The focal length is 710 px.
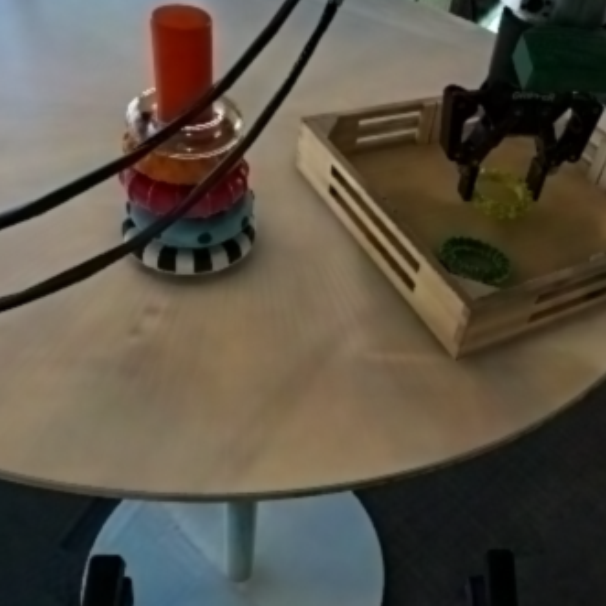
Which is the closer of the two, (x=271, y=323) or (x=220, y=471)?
(x=220, y=471)

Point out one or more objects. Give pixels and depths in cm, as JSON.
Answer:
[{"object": "lime green ring", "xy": [480, 196], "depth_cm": 62.5}]

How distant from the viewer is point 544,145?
0.596 metres

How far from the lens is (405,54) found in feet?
3.028

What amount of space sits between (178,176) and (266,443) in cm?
19.8

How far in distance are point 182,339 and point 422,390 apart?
17.8 centimetres

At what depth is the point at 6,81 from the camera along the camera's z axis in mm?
778

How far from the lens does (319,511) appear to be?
1.597 m

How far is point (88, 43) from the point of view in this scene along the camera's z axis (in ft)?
2.817

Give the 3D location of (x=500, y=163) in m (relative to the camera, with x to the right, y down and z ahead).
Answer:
(0.213, -0.150, 0.735)

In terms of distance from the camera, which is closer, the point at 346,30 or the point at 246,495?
the point at 246,495

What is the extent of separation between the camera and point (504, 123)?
0.575 meters

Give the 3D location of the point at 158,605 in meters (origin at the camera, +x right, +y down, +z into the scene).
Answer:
(-0.270, 0.581, 1.443)

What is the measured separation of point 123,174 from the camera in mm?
548

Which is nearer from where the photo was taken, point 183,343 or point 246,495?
point 246,495

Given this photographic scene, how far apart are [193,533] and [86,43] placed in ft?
3.435

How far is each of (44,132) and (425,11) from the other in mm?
604

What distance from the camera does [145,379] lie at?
19.84 inches
